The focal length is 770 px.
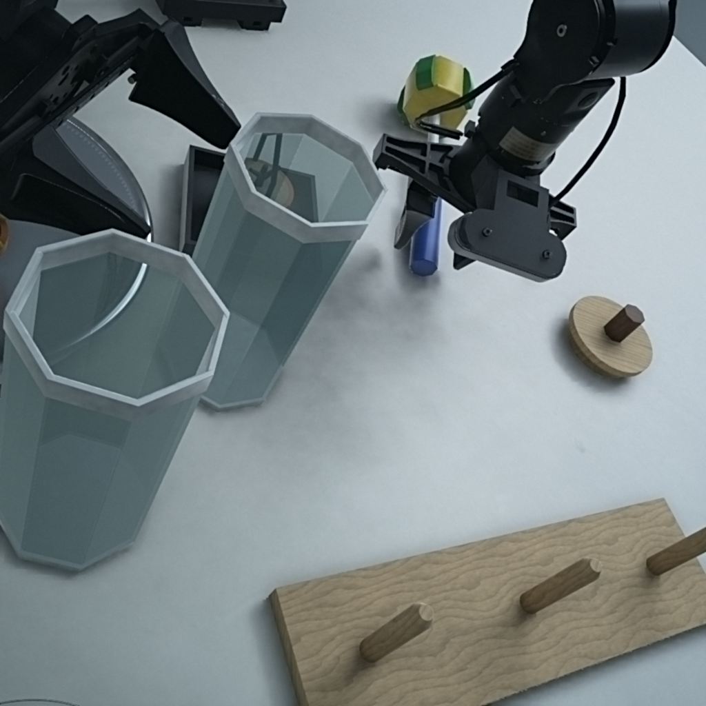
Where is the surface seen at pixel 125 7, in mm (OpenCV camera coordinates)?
(-206, -313, 702)

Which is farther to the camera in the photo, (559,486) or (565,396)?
(565,396)

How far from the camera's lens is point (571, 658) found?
48.4 cm

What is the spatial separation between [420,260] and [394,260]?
26mm

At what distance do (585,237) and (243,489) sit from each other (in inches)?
18.59

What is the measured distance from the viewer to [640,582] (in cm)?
54.0

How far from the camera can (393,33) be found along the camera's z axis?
33.89 inches

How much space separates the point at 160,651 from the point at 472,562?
20.0 cm

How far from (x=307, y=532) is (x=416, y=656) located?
9.6 centimetres

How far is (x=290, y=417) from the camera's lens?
52.2cm

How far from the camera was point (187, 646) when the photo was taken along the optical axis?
16.31 inches

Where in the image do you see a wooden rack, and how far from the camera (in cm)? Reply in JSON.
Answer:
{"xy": [580, 607], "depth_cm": 50.9}

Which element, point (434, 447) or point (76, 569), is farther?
point (434, 447)

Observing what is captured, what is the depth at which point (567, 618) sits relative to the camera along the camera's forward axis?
50.0 cm

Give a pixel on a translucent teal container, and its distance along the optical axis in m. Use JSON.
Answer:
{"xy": [130, 304], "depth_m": 0.352}

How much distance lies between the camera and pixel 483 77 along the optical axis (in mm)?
884

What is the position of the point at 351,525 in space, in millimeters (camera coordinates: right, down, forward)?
(-1, 110, 494)

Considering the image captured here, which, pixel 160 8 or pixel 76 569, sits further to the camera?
pixel 160 8

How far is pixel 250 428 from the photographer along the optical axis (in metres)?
0.505

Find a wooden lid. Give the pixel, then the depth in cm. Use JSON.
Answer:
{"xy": [611, 347], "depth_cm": 66.3}
